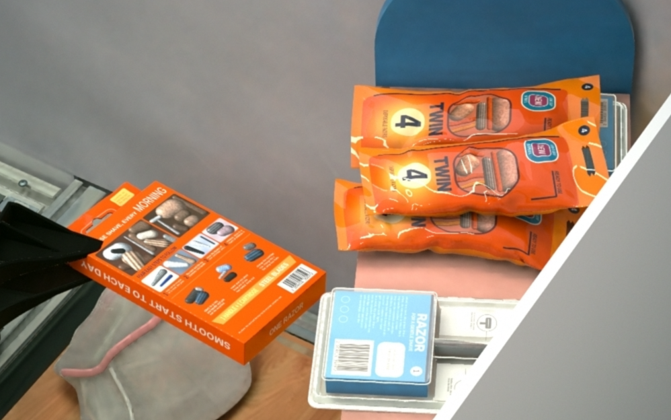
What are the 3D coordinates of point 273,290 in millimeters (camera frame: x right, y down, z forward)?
(-47, 61, 1622)

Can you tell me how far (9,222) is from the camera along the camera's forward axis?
165.7cm

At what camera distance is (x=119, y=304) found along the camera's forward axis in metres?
2.005

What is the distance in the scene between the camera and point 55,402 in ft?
6.547

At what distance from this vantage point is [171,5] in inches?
75.59

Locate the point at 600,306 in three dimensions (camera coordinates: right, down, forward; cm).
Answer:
(11.4, 4.1, 91.9)

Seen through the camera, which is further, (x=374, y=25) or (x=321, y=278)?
(x=374, y=25)

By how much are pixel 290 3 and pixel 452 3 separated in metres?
0.251

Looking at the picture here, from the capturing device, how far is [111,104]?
2.075 meters

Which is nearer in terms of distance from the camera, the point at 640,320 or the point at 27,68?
the point at 640,320

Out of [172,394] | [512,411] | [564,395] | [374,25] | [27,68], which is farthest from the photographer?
[27,68]

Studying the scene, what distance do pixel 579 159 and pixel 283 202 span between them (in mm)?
538

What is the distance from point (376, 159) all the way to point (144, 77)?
501 mm

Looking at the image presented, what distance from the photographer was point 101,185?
218.0 cm

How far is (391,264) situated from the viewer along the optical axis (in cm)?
154.8

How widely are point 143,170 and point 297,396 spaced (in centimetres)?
29.1

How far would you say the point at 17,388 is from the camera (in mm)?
2019
